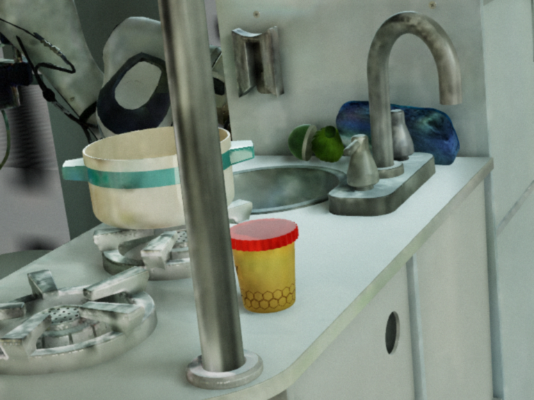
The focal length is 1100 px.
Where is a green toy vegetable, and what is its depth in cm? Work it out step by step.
Pixel: (331, 142)
Opposite edges: (320, 128), (333, 162)
Size in pixels = √((333 - 320)² + (162 - 128)²) = 36 px
Actual size ≈ 3.7 cm
Depth = focal length × actual size / size in pixels = 1100 × 3.7 / 36 = 113.1 cm
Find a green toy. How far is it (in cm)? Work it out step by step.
Pixel: (302, 148)
Opposite edges: (298, 158), (304, 124)
Size in pixels = √((304 - 298)² + (158 - 124)²) = 35 px
Actual size ≈ 3.6 cm
Depth = focal length × actual size / size in pixels = 1100 × 3.6 / 35 = 113.1 cm
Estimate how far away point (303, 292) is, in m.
0.784
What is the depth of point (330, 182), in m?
1.090
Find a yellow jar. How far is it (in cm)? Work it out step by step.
Pixel: (277, 278)
Opposite edges: (238, 282), (295, 275)
Size in pixels = √((295 - 238)² + (282 - 275)²) = 57 px
Actual size ≈ 3.9 cm
Depth = focal length × actual size / size in pixels = 1100 × 3.9 / 57 = 75.3 cm
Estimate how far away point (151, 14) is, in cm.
315.4
